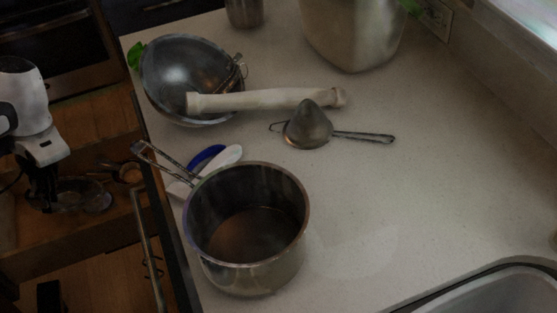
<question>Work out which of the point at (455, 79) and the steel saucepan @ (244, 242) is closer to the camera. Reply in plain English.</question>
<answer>The nearer to the camera, of the point at (455, 79) and the steel saucepan @ (244, 242), is the steel saucepan @ (244, 242).</answer>
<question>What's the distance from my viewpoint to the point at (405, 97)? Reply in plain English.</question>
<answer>In this image, the depth of the point at (405, 97) is roughly 92.6 centimetres.</answer>
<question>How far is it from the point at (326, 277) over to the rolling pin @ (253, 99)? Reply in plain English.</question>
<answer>The rolling pin @ (253, 99) lies at a distance from the point at (326, 277) of about 34.0 centimetres.</answer>
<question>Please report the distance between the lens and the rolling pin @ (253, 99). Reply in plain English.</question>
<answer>The photo places the rolling pin @ (253, 99) at a depth of 85.9 centimetres.</answer>
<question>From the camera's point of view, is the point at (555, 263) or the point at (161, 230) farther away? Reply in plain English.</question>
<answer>Seen from the camera, of the point at (161, 230) and the point at (555, 263) the further one is the point at (161, 230).</answer>
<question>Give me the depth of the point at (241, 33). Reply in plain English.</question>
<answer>The photo places the point at (241, 33) at a depth of 111.0 centimetres.</answer>
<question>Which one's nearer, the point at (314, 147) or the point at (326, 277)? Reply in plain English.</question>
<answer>Between the point at (314, 147) and the point at (326, 277), the lens is nearest to the point at (326, 277).</answer>
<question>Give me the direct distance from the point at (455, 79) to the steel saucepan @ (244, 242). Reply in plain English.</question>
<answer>Going straight from the point at (455, 79) to the steel saucepan @ (244, 242) covers 53.2 centimetres.</answer>
